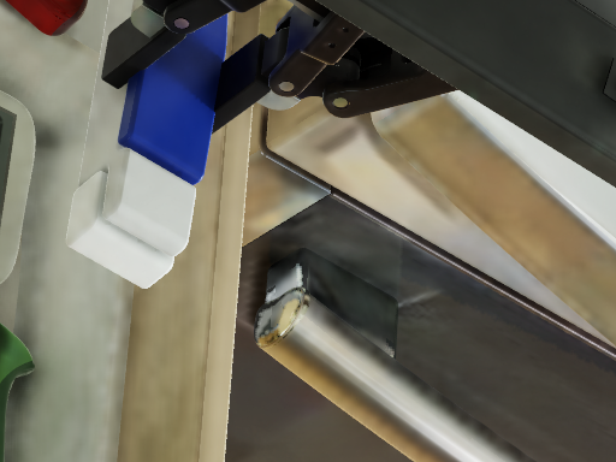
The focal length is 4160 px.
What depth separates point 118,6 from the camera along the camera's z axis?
4.614 feet

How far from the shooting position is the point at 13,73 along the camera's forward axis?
1.509m

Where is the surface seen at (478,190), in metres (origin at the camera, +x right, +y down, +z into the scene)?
(0.061, -0.014, 1.488)

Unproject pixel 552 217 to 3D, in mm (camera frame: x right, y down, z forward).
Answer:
(88, -5, 1491)

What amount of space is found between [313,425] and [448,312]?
10.0 centimetres

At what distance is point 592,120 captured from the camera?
1235 mm

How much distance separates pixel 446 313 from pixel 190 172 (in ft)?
0.886

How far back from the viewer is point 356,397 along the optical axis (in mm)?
1575

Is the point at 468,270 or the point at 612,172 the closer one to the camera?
the point at 612,172

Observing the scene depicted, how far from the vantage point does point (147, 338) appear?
1447 millimetres

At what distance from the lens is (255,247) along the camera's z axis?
1.579 metres

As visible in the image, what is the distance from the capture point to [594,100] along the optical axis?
123.6 cm

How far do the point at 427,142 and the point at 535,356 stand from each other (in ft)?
0.592

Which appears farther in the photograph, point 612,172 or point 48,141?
point 48,141

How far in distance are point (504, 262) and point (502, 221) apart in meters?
0.082

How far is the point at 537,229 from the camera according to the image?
1.497 metres

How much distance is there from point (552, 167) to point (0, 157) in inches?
7.77

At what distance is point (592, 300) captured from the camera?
1521 millimetres

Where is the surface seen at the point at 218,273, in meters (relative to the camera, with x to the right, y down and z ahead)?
(-0.031, 0.015, 1.435)

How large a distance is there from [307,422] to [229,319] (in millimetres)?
254
